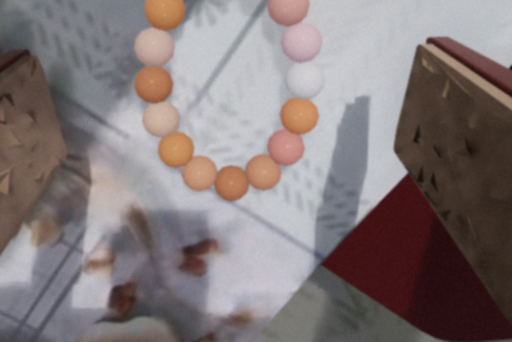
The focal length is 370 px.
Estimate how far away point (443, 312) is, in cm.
40.8
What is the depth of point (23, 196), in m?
0.06
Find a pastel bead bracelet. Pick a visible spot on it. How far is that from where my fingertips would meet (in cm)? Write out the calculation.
Where the fingertips would meet: pixel (225, 103), depth ~ 7.0 cm
Pastel bead bracelet: pixel (306, 39), depth ~ 7.7 cm
Ahead = object depth - fingertip depth = 7.7 - 7.0 = 0.7 cm
Right of the fingertips ~ 1.7 cm
Down from the fingertips ~ -1.4 cm
Straight-line distance = sqrt(ahead**2 + right**2 + down**2) = sqrt(0.7**2 + 1.7**2 + (-1.4)**2) = 2.3 cm
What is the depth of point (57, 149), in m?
0.07
